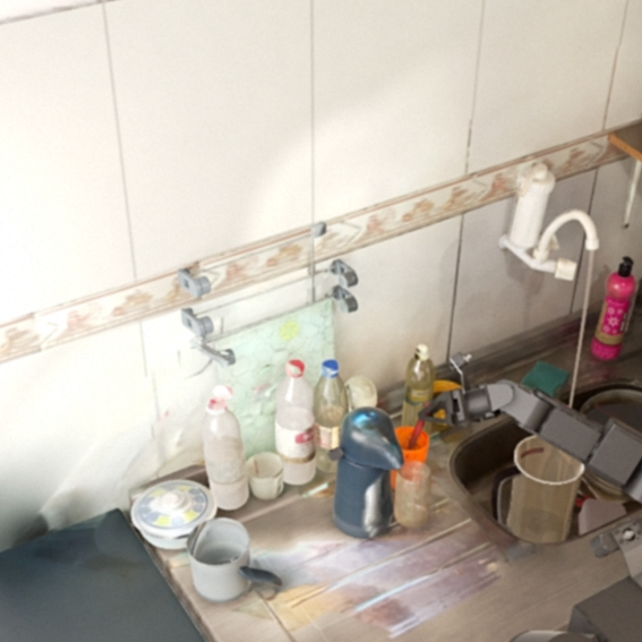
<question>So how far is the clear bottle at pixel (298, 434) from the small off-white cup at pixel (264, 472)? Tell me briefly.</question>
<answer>Somewhere around 14 cm.</answer>
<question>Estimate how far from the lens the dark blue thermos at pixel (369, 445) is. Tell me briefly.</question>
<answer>Roughly 206 cm from the viewpoint.</answer>
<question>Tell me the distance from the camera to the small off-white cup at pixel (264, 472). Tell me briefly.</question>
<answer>Approximately 231 cm.</answer>
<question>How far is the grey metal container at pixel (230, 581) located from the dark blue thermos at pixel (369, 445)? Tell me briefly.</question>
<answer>35 cm or so.</answer>
